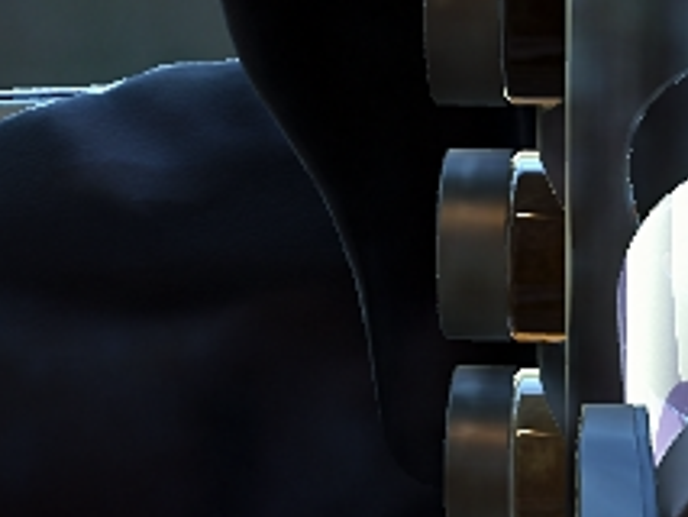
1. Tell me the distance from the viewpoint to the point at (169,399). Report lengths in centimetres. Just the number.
50.2
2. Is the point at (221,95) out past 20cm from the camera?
yep
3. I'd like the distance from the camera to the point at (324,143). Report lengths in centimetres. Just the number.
43.5
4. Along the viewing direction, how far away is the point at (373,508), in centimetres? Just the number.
48.3
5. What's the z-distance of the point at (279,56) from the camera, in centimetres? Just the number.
42.6
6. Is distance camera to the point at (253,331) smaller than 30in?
yep
